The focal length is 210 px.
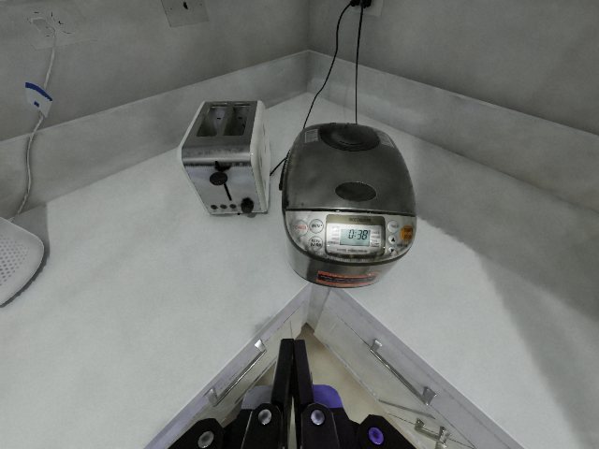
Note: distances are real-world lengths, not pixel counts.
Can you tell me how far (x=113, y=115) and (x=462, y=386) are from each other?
961 mm

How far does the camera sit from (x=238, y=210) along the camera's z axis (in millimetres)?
496

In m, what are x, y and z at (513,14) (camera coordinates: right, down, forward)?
(0.496, -0.487, 0.476)

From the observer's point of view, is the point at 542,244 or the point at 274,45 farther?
the point at 274,45

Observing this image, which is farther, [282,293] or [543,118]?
[543,118]

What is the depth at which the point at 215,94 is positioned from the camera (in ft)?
2.29

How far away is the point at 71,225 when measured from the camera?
0.51 metres

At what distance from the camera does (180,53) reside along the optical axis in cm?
58.9

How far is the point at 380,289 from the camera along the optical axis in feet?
1.37

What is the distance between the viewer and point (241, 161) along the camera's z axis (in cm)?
38.8

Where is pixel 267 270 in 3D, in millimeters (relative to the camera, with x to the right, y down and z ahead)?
(-69, 100, 441)

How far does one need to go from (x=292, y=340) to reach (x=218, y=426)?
1.95 inches

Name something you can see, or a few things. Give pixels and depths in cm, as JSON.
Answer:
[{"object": "rice cooker", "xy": [331, 203], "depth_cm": 29.9}, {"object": "toaster", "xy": [233, 152], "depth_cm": 38.3}, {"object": "black cable", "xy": [353, 2], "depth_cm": 64.2}]

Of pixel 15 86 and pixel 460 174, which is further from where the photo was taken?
pixel 460 174

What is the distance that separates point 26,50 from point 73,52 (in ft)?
0.23

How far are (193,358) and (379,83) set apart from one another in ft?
3.14

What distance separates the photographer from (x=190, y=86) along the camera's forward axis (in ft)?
2.10

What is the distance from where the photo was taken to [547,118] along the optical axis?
20.74 inches
